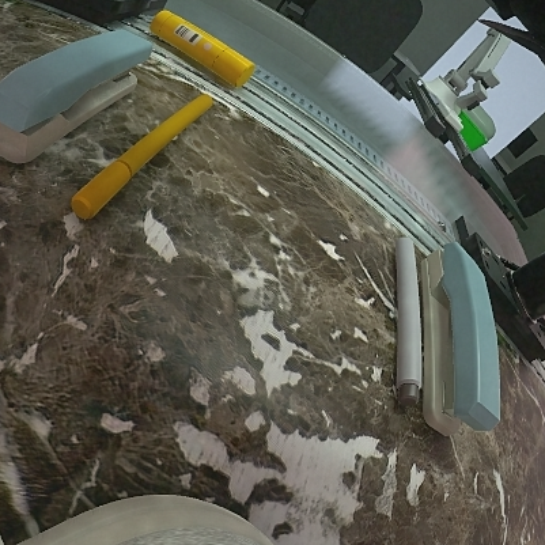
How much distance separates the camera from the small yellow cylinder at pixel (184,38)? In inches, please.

9.9 inches

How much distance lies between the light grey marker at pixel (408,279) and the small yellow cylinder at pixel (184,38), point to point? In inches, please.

10.2 inches

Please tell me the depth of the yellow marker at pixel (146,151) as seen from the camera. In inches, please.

6.3 inches

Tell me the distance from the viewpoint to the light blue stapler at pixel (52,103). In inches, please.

4.7 inches

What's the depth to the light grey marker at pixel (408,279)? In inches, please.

9.2 inches

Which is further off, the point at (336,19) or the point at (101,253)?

The point at (336,19)

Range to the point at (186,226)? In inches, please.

6.4 inches

